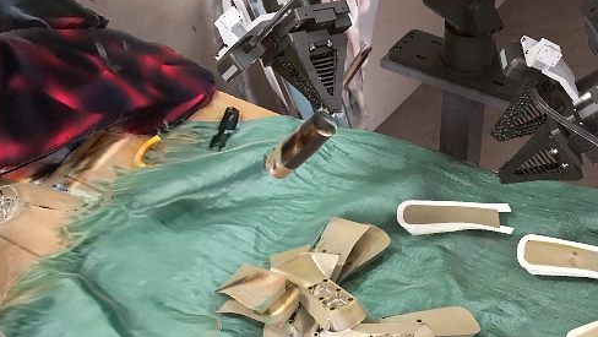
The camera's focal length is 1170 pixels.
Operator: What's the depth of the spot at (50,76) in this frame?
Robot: The camera is separated from the spot at (50,76) by 1.39 m.
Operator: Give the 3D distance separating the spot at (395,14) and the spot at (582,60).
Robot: Measured point to point, the spot at (395,14) and the spot at (582,60) are 0.56 m apart.
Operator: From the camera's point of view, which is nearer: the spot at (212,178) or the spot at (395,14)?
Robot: Depth-wise, of the spot at (212,178) and the spot at (395,14), the nearer is the spot at (212,178).
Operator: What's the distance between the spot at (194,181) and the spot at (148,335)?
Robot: The distance from the spot at (194,181) to the spot at (148,335) is 0.22 m.
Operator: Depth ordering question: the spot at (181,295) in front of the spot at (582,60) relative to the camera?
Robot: Yes.
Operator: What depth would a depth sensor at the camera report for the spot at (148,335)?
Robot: The spot at (148,335) has a depth from the camera of 1.19 m.
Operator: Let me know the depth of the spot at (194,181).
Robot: From the viewpoint of this photo, the spot at (194,181) is 1.34 m away.
